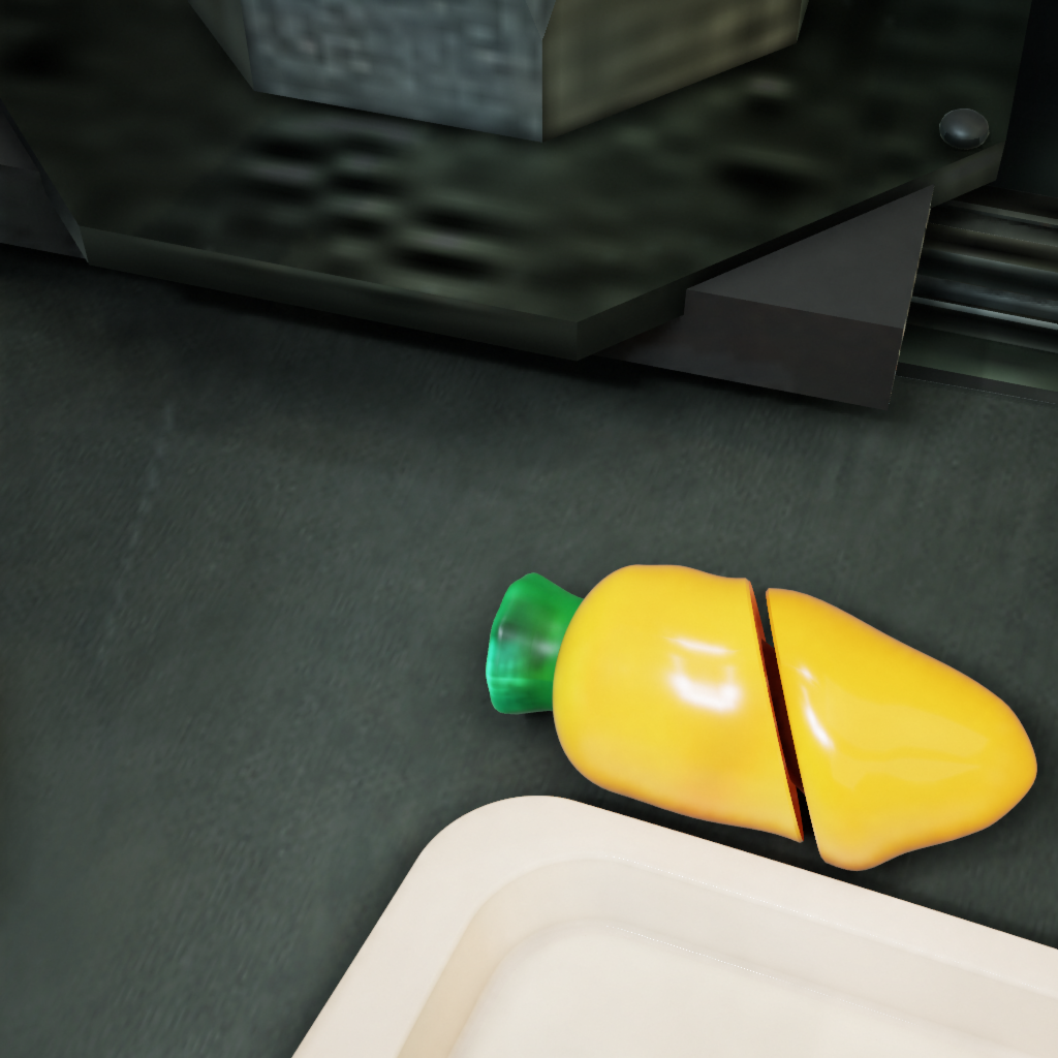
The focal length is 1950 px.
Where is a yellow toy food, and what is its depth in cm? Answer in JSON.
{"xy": [666, 649], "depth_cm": 27.2}
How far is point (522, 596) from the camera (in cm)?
29.1
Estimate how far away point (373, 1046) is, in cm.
25.9
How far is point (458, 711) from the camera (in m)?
0.31
